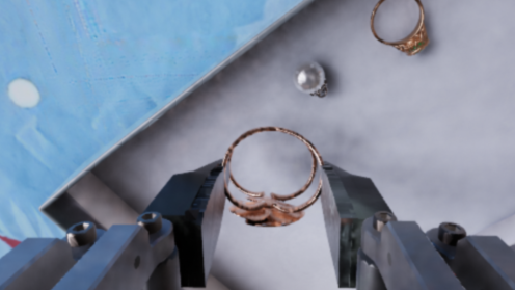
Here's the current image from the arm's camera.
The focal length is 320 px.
The width across the pearl jewelry located at <315, 77> works out to 0.5 inches.
Along the camera's viewing axis, the pearl jewelry located at <315, 77> is 5.2 inches out.
